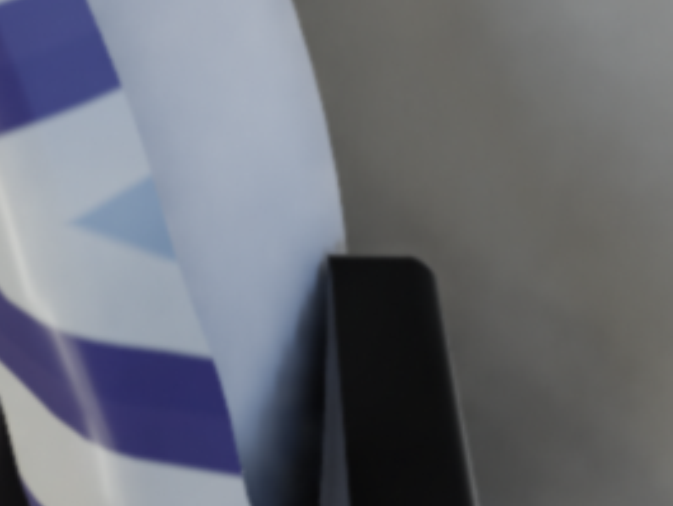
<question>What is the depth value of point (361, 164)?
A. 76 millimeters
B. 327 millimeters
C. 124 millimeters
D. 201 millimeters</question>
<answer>C. 124 millimeters</answer>
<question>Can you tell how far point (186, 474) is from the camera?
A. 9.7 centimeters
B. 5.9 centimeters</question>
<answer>B. 5.9 centimeters</answer>
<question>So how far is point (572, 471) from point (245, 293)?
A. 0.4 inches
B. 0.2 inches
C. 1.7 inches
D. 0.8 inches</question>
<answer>C. 1.7 inches</answer>
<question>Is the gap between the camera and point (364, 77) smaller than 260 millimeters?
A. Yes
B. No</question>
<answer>A. Yes</answer>
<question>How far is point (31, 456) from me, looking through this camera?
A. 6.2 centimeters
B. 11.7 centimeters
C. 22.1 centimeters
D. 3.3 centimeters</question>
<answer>A. 6.2 centimeters</answer>
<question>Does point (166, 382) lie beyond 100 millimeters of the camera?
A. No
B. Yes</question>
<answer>A. No</answer>
